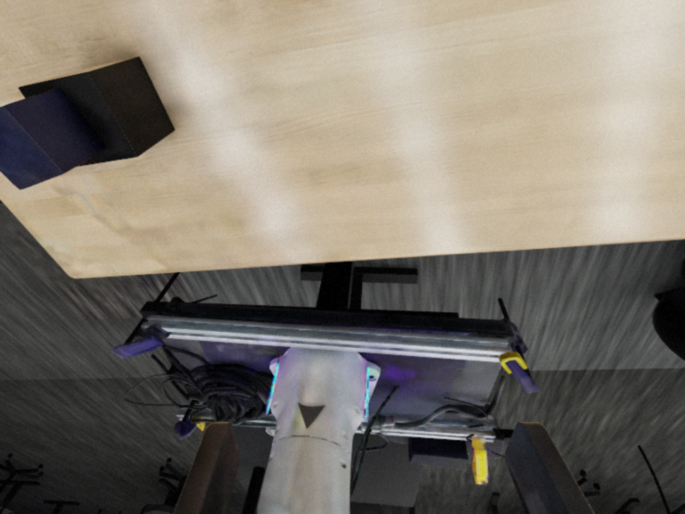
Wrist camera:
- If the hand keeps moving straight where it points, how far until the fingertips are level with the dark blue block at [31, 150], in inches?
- Approx. 6.6 in.
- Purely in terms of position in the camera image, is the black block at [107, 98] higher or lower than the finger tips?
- The black block at [107, 98] is higher in the camera image.
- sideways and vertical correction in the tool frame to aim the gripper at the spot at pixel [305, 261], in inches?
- The sideways and vertical offset from the gripper's axis to the spot at pixel [305, 261] is 2.3 in to the left and 4.8 in down.
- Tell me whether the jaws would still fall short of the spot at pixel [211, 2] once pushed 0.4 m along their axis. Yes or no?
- No
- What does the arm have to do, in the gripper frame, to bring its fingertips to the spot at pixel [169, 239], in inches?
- The fingertips will meet the spot at pixel [169, 239] after a gripper-frame move of 9.2 in to the left, 3.8 in down and 12.2 in forward.
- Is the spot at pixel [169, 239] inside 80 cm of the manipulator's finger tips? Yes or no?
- Yes
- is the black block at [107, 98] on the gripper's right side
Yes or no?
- No
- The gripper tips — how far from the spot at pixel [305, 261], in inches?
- 12.9 in in a straight line.
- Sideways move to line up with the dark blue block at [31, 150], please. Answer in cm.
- Something like 22.9 cm to the left.
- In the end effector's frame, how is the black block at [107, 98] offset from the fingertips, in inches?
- Move the gripper 7.6 in to the left, 3.0 in up and 8.4 in forward.
